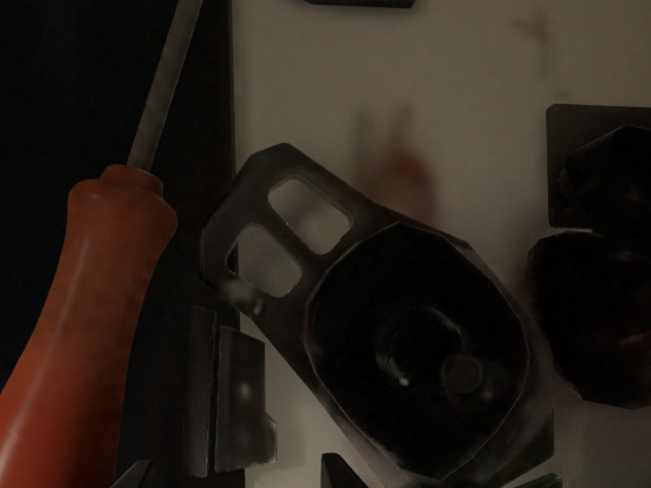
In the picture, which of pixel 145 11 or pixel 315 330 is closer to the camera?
pixel 315 330

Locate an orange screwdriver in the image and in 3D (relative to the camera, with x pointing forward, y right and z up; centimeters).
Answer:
(49,434), at (11.0, -5.1, -3.5)

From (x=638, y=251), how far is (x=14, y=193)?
0.141 m

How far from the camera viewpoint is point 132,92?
0.482ft

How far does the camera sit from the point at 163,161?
146 mm

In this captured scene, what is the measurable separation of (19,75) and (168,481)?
10.2cm

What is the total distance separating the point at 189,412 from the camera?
0.432 feet

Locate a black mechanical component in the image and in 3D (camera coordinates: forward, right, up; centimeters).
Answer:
(417, 318), at (12.6, 1.9, -1.5)

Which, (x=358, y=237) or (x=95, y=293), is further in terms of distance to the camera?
(x=358, y=237)

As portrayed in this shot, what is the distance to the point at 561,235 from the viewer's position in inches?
5.62

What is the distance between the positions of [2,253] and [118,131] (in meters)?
0.039

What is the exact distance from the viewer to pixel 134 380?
13.9cm

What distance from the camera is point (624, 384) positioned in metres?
0.137

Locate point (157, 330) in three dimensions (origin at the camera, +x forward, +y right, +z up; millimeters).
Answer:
(141, -39, -20)

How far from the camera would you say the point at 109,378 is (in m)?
0.119

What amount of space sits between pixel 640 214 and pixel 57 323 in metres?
0.125

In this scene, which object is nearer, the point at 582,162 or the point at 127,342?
the point at 127,342

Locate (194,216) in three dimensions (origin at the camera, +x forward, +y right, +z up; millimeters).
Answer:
(145, -31, 6)

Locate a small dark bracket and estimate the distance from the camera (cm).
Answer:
(245, 405), 13.7 cm

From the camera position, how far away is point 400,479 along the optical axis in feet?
0.444
